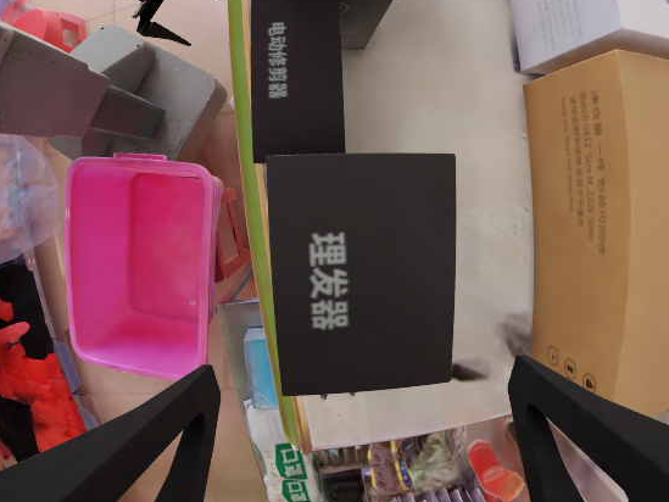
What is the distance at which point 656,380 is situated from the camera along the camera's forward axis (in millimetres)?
209

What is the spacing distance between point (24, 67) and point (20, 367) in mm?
1454

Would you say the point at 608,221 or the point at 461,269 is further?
the point at 461,269

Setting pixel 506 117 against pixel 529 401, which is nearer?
pixel 529 401

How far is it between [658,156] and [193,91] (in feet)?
4.489

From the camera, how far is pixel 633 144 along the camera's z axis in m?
0.178

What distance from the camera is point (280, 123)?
15.6 centimetres

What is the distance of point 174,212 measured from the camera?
115.1 centimetres

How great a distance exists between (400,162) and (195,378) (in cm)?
8.8

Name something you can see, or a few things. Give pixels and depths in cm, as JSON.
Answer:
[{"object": "pink plastic basket", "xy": [137, 299], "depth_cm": 119.7}, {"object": "black hair clipper box", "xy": [344, 212], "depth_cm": 12.4}, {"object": "cardboard box", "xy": [633, 318], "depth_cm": 19.8}]

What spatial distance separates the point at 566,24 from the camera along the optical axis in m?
0.209

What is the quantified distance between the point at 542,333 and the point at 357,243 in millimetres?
261

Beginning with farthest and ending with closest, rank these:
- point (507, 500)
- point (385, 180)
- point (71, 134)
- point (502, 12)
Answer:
point (71, 134) > point (507, 500) > point (502, 12) > point (385, 180)

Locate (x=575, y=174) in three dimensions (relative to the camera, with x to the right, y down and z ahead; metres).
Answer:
(0.167, -0.053, 0.238)

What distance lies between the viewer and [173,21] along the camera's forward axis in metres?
1.424

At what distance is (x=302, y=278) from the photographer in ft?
0.415

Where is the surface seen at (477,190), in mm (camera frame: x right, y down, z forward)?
(114, -48, 303)

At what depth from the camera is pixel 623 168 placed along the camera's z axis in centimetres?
18.7
